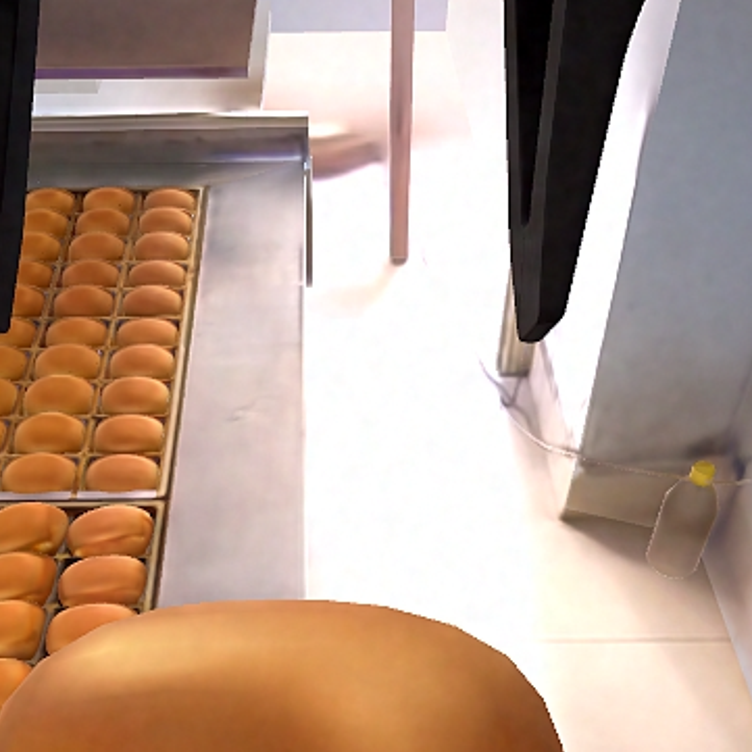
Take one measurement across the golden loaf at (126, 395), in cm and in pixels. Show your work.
Real size ≈ 5.9 cm
Opposite edges: (99, 395), (168, 395)
Size in the image = 168 - 99 = 69 px
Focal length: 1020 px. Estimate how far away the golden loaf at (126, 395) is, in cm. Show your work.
Depth = focal length · real size / size in the image = 1020 · 5.9 / 69 = 87.2 cm
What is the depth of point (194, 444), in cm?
83.7
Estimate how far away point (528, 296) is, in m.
0.135
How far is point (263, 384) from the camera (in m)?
0.892
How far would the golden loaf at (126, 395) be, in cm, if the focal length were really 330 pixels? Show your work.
Depth = focal length · real size / size in the image = 330 · 5.9 / 69 = 28.2 cm
